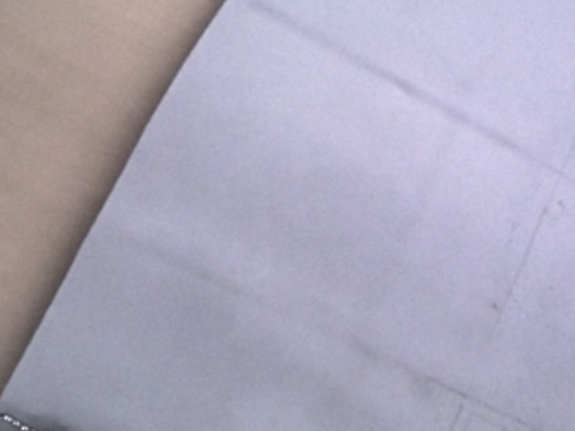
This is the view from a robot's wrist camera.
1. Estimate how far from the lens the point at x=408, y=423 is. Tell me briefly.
The z-distance from the camera to the point at x=408, y=423 is 28.5 centimeters.
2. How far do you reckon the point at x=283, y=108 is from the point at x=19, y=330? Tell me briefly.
The point at x=283, y=108 and the point at x=19, y=330 sit about 16.1 centimeters from each other.
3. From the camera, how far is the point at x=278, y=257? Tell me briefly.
The camera sees the point at x=278, y=257 at a depth of 27.8 centimeters.
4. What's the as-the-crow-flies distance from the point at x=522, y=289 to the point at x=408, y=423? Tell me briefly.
As the crow flies, the point at x=522, y=289 to the point at x=408, y=423 is 9.0 centimeters.
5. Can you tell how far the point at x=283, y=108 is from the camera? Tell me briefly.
In camera coordinates, the point at x=283, y=108 has a depth of 28.1 centimeters.
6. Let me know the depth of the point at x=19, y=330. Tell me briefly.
The point at x=19, y=330 lies at roughly 28.0 centimeters from the camera.
